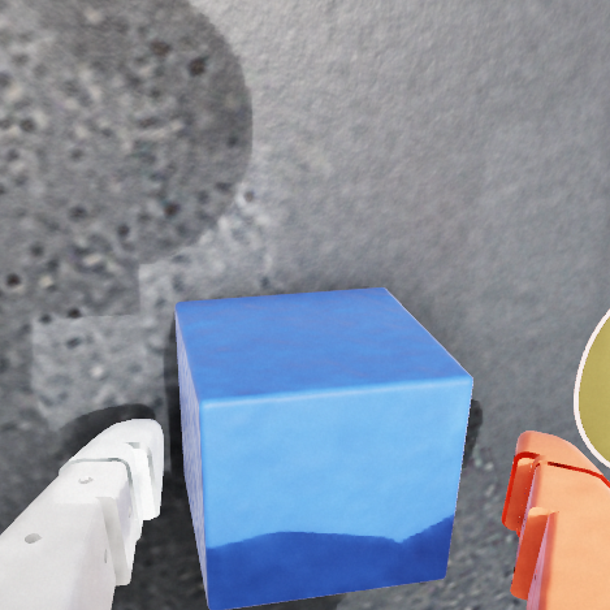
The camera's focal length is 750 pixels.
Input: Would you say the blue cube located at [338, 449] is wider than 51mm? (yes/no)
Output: no
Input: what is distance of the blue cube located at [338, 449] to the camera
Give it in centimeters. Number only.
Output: 8.1
